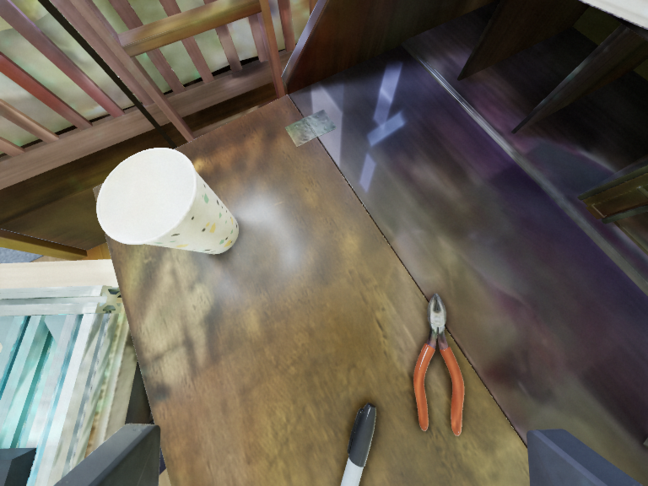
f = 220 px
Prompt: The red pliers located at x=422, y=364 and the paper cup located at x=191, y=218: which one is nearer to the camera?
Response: the paper cup

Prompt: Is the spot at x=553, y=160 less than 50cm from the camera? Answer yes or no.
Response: yes

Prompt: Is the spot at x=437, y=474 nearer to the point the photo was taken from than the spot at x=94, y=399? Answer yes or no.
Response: yes

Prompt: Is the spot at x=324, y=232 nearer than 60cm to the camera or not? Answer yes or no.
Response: yes

